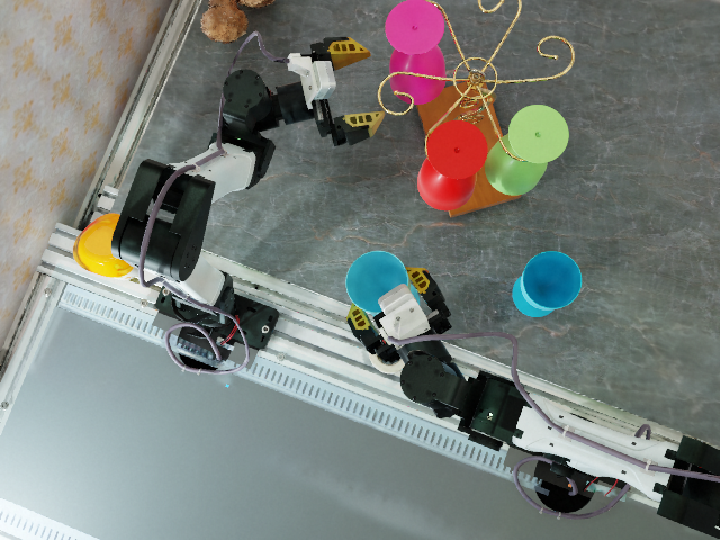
Q: The red wine glass near (440, 180) and the blue wine glass near (546, 289): which one is nearer to the camera?
A: The red wine glass
Q: The wine glass rack near (477, 91) and the point at (452, 44): which one is nearer to the camera?
A: The wine glass rack near (477, 91)
Q: The point at (1, 266): less than 3 ft from camera? Return a boolean.
A: False
Q: Find out if the point at (678, 369) is farther than 9.5 ft from the camera
Return a boolean.
A: False
Q: Camera-to-point at (115, 100) range, in feet?
A: Roughly 5 ft
Q: Please estimate how far the point at (1, 266) lies from the red wine glass near (440, 180). (in feet)
A: Roughly 2 ft
